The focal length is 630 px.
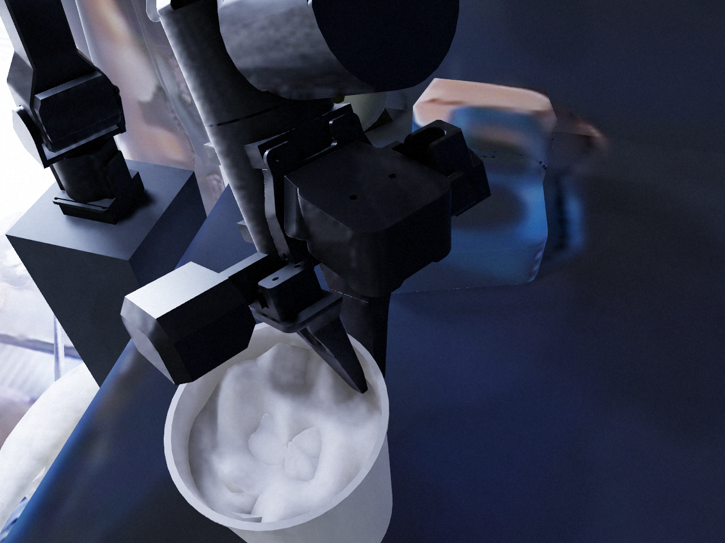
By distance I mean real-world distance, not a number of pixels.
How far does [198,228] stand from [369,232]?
545 mm

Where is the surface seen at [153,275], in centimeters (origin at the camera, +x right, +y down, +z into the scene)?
(-21.6, 0.4, 65.5)

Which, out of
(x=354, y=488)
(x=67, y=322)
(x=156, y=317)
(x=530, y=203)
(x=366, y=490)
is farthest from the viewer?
(x=67, y=322)

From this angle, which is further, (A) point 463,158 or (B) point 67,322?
(B) point 67,322

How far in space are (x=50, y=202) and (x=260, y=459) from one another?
18.30 inches

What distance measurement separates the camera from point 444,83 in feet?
2.166

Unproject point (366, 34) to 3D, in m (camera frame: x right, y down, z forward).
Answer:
(0.001, -0.070, 0.185)

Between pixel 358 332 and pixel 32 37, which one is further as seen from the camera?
pixel 32 37

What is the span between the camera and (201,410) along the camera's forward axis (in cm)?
34.2

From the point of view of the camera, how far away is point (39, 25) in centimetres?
48.2

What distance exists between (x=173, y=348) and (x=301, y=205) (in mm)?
74

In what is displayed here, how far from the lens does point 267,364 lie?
1.162 feet

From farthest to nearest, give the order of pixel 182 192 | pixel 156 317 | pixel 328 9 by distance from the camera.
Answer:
pixel 182 192
pixel 156 317
pixel 328 9

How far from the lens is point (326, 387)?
342 mm

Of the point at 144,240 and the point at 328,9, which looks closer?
the point at 328,9

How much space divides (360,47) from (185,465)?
0.227m

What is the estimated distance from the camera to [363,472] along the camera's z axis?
28.6cm

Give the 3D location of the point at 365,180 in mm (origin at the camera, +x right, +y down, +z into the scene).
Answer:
(1, -36, 247)

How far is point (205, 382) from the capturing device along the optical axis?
13.95 inches

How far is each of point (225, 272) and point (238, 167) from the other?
0.159ft

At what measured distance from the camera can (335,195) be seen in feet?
0.790

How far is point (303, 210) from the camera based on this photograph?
24.6 cm

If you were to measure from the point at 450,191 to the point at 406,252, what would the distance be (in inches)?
1.12
